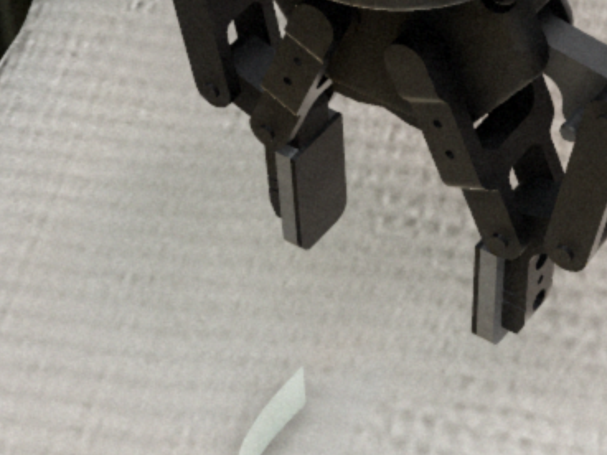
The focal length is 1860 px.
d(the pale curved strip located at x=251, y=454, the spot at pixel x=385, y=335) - 7.0 cm
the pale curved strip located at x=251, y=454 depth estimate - 58.1 cm
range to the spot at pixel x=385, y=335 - 62.4 cm
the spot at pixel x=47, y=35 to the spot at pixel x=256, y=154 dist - 11.1 cm
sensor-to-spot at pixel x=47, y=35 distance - 74.1 cm
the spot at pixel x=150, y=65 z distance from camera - 72.6 cm
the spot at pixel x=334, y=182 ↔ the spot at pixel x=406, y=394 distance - 11.3 cm
